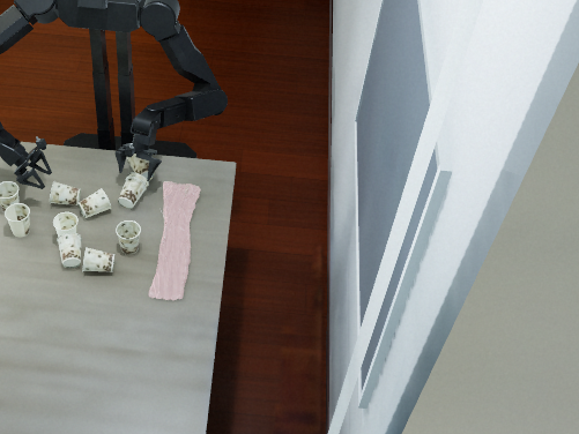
what is distance of the cream patterned paper cup located at column 98, row 260 to the camera
Give it in cm. Digits only.
241
Pixel column 71, row 66 vs the pink wrinkled strip located at column 170, row 246: is the first one farther from the camera? (Y/N)
Y
Answer this for the image: pixel column 327, row 418 closer to the camera than pixel column 199, row 268? (Y/N)
N
